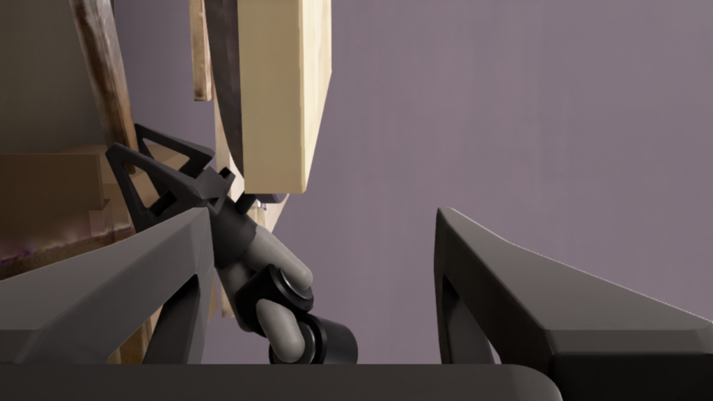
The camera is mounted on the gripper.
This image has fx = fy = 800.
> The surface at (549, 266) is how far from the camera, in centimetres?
10.6 cm
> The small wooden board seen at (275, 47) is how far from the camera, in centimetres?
22.0 cm
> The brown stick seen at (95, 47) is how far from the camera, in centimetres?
64.9 cm
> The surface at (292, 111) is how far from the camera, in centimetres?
22.4 cm
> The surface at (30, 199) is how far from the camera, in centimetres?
168.8 cm
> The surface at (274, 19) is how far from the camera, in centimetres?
21.8 cm
